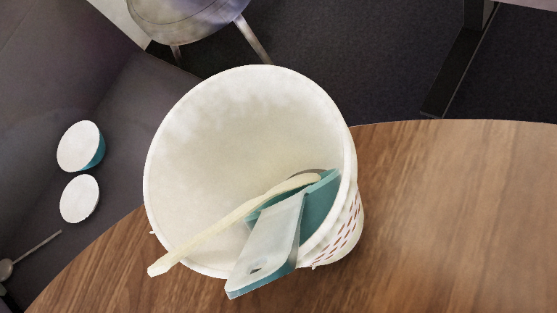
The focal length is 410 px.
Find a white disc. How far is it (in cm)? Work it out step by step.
Location: (82, 190)
Edge pixels: (62, 215), (96, 181)
Size in the image = √((96 - 62)² + (215 - 181)²) = 48 px
Real size ≈ 14.9 cm
Distance = focal length × real size / size in the image = 410 × 14.9 / 48 = 127.3 cm
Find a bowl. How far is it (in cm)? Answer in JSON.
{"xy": [72, 155], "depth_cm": 137.9}
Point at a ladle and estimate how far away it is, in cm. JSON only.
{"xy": [6, 270], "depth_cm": 133.1}
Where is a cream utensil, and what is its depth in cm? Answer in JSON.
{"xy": [227, 221], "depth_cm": 16.9}
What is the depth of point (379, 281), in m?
0.243
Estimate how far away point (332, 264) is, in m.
0.257
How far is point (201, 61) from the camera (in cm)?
184.4
